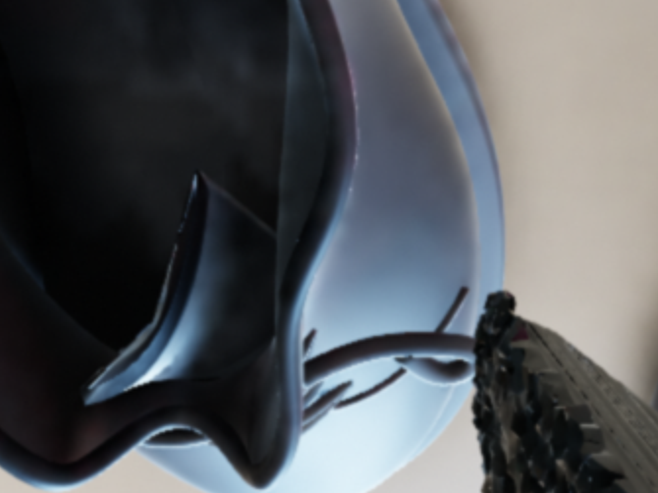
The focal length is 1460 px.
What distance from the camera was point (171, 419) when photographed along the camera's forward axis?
0.661 ft

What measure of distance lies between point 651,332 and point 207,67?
142mm

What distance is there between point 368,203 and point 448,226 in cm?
3.8

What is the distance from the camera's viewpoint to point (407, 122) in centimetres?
25.9

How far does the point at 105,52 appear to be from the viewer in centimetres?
27.1

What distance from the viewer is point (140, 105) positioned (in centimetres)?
28.2

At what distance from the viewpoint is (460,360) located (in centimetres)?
20.5

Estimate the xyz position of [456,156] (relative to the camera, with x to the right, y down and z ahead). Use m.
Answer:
(0.025, -0.018, 0.283)

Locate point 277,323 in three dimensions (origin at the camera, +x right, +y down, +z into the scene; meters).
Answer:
(-0.006, 0.009, 0.172)

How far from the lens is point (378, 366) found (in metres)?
0.297

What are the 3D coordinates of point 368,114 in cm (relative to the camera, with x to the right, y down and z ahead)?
(0.7, -2.2, 24.3)

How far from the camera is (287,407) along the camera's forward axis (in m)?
0.178

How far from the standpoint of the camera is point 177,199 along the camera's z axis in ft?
0.990

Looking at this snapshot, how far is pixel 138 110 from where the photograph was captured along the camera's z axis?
11.14 inches
